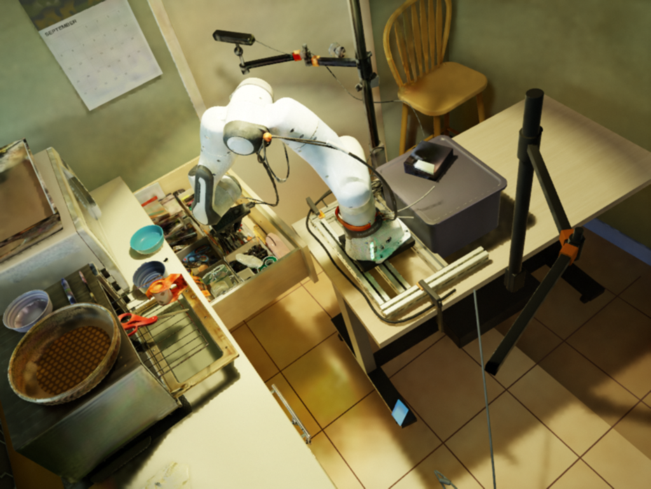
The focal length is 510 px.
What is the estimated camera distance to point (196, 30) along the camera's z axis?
1.961 meters

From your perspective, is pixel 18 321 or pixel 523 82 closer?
pixel 18 321

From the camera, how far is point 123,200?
6.508 feet

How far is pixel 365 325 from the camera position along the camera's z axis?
1.591m

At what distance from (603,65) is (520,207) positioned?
3.739 ft

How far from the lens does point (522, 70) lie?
96.22 inches

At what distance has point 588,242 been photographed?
2579 millimetres

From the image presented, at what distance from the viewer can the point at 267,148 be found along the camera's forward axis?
247.0 centimetres

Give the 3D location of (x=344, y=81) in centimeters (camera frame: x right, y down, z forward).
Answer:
(9.5, -80.1, 251.2)

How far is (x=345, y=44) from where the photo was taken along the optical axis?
239.2cm

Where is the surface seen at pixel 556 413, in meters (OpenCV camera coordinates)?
(0.932, 0.681, 2.062)

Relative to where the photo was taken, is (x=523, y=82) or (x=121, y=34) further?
(x=523, y=82)

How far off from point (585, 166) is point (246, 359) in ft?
4.472

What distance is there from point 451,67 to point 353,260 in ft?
4.822

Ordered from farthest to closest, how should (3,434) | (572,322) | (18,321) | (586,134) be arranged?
(572,322)
(586,134)
(3,434)
(18,321)

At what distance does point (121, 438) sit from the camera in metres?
1.248

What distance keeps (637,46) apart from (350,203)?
4.516ft

